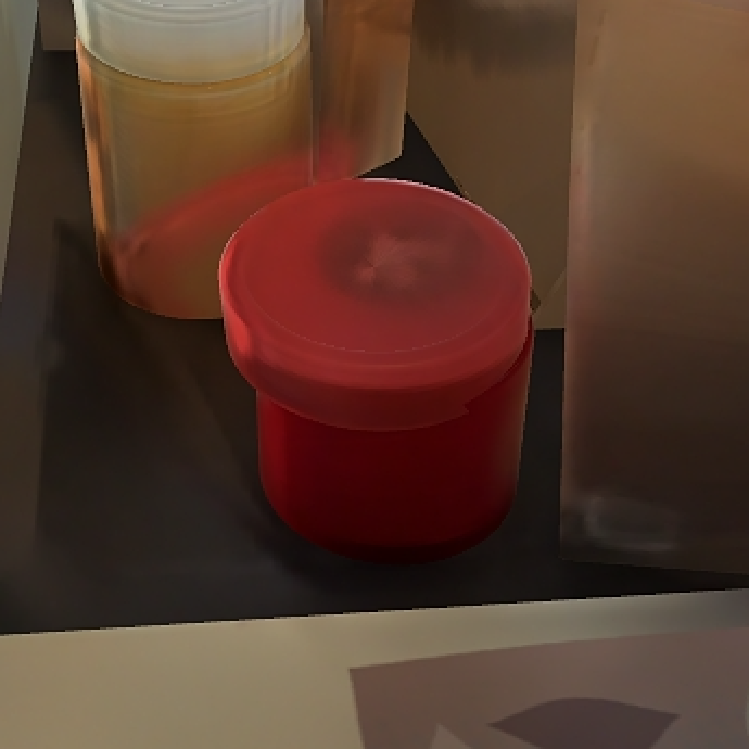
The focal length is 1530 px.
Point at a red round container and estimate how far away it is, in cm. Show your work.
Position in the image: (344, 498)
Edges: (269, 499), (523, 423)
Span in pixels = sqrt((523 - 269)^2 + (499 - 423)^2) = 265 px
Real span: about 7.4 cm
Distance from the camera = focal length * real span / span in pixels = 1530 * 7.4 / 265 = 42.7 cm
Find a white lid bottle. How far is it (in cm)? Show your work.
Position in the image: (144, 187)
Edges: (89, 178), (312, 163)
Span in pixels = sqrt((312 - 89)^2 + (178 - 163)^2) = 224 px
Real span: about 7.1 cm
Distance from the camera = focal length * real span / span in pixels = 1530 * 7.1 / 224 = 48.5 cm
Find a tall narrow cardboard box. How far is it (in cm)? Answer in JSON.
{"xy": [713, 361], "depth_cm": 38.1}
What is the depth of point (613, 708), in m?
0.301
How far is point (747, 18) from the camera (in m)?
0.336
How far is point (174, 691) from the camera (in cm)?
30.7
